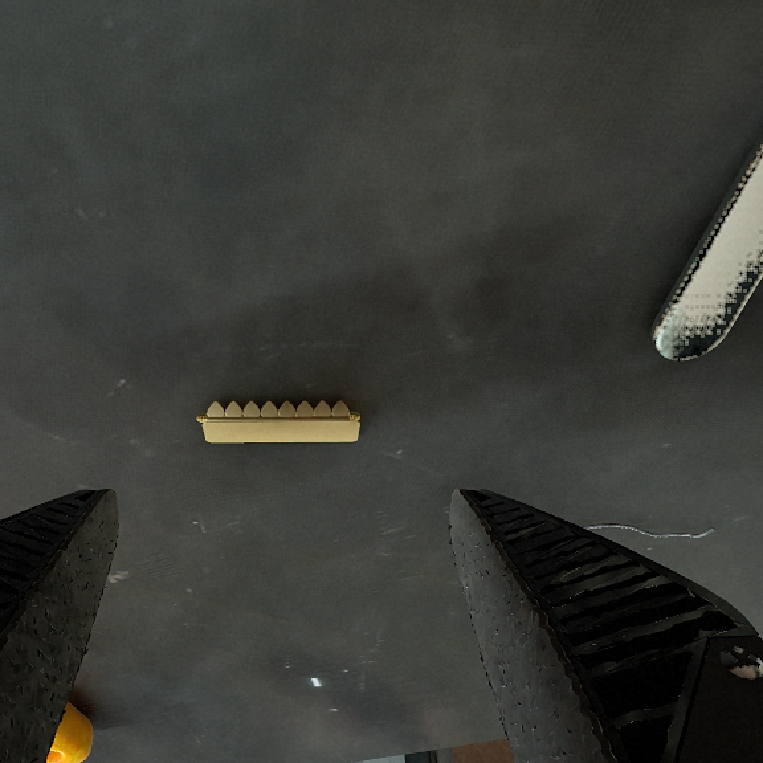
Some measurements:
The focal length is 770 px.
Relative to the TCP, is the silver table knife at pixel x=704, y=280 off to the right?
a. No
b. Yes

b. Yes

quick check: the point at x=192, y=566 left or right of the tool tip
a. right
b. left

b. left

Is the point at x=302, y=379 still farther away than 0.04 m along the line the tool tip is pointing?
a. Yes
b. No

b. No

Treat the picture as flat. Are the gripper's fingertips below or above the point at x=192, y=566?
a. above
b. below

a. above

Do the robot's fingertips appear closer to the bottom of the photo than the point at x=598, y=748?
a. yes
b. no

b. no

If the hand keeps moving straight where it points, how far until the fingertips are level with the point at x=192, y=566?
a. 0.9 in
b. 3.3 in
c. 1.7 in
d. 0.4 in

c. 1.7 in

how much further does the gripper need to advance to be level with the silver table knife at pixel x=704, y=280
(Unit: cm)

0.6 cm.

